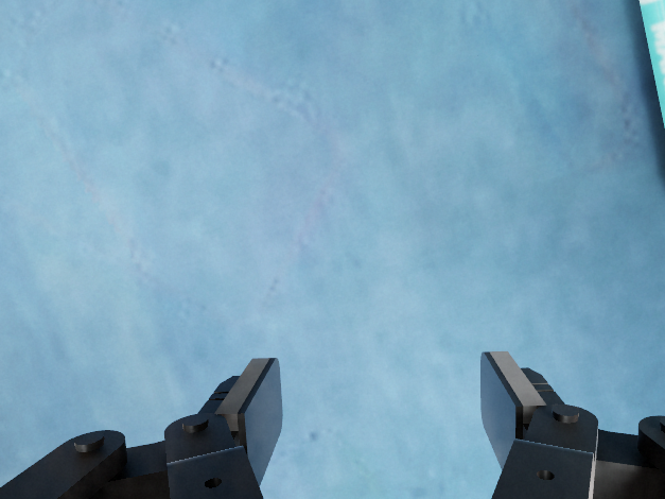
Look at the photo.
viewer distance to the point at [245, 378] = 5.3 inches.
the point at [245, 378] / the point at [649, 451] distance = 3.5 inches.
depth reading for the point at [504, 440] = 4.8 inches.
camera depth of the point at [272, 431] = 5.5 inches.
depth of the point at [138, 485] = 4.0 inches.
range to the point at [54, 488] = 3.6 inches.
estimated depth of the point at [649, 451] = 3.6 inches.
